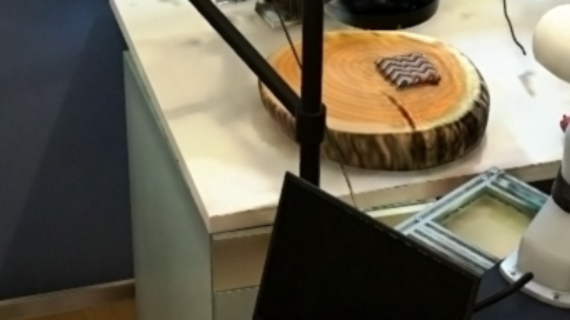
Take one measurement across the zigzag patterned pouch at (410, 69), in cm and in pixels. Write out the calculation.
Actual size ≈ 8.4 cm
Edges: (383, 74), (433, 65)
Size in the image = √((433 − 383)² + (74 − 65)²) = 51 px
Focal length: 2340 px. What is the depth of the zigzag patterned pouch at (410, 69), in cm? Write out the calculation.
Depth = focal length × actual size ÷ size in the image = 2340 × 8.4 ÷ 51 = 385.4 cm
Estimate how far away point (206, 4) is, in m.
3.602
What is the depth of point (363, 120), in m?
3.779
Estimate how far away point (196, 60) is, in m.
4.094
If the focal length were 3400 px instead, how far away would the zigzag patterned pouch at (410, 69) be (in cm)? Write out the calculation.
Depth = focal length × actual size ÷ size in the image = 3400 × 8.4 ÷ 51 = 560.0 cm
